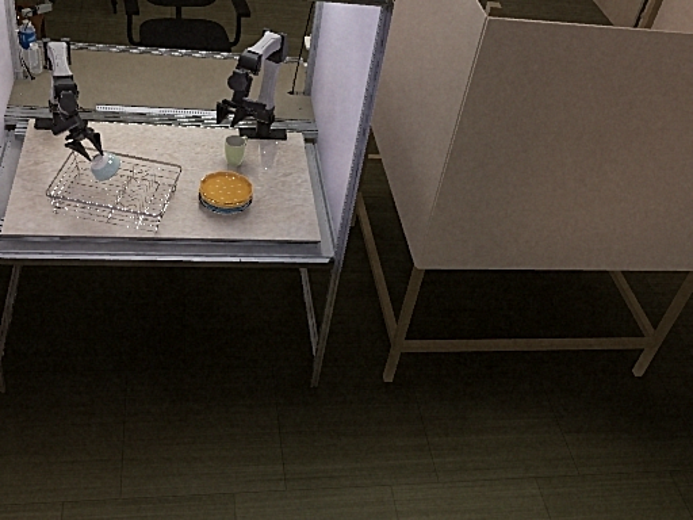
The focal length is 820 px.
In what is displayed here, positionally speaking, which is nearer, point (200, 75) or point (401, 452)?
point (401, 452)

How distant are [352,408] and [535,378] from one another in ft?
2.87

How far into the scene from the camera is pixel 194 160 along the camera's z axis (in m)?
3.24

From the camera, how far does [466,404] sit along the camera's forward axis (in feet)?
11.54

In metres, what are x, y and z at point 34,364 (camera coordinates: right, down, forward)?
(-1.264, 0.425, 3.324)

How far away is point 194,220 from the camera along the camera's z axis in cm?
297.2

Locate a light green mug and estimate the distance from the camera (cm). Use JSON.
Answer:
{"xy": [232, 146], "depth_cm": 317.6}

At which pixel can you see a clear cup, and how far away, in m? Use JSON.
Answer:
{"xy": [268, 153], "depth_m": 3.200}

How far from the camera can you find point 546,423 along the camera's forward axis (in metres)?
3.51

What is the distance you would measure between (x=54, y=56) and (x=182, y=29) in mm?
1844

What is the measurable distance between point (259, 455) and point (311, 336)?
557 millimetres

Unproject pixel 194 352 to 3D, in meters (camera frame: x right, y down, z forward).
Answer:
(-0.649, 0.395, 3.499)

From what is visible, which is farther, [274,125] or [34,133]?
[274,125]

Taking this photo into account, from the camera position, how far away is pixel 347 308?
3841 mm

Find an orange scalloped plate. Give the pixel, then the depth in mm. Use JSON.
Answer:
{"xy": [228, 188], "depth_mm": 3047}

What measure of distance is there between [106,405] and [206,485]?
53.8 cm

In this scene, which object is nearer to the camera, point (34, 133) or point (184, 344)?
point (34, 133)

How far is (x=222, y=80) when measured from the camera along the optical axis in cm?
371.3

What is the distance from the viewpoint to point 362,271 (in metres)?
4.05

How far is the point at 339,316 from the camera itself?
3793 mm

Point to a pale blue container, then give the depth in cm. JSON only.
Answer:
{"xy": [99, 161], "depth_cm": 283.0}
